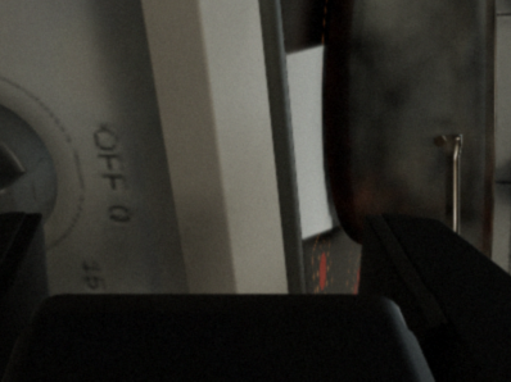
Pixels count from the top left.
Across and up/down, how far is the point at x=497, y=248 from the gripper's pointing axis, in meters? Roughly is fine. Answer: Right 0.18 m; down 0.16 m
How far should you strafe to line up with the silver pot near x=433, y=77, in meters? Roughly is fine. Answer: Right 0.07 m
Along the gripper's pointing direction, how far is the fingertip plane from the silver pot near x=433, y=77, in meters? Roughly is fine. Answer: About 0.11 m
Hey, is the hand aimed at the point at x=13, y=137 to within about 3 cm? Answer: No
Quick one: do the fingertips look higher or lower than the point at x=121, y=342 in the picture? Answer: Higher
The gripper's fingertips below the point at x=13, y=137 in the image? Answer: Yes
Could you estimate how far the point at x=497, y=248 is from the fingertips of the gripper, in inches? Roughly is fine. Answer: About 14 in
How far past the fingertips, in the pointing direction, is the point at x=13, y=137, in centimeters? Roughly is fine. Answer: About 5 cm
